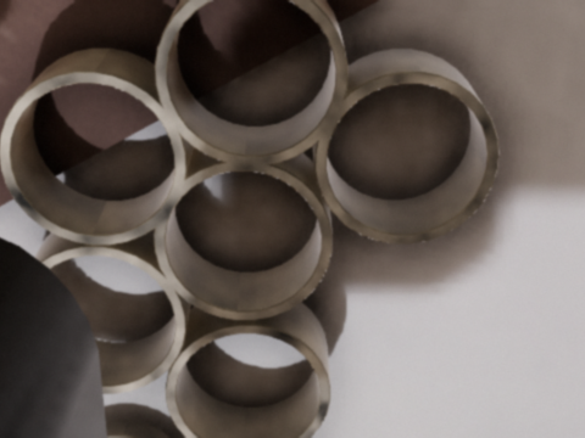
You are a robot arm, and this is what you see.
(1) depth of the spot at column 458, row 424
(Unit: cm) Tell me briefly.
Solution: Looks like 17.0 cm.
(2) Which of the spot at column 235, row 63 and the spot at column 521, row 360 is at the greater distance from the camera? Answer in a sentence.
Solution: The spot at column 521, row 360 is the more distant one.
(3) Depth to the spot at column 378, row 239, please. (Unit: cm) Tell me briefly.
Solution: Around 14.0 cm.
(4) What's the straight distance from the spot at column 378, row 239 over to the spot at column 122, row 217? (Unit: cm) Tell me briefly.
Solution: Best guess: 4.0 cm.
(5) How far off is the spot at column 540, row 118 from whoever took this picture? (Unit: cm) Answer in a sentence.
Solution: It's 14.8 cm away.
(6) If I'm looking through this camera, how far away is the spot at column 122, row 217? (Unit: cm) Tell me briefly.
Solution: 14.5 cm from the camera.
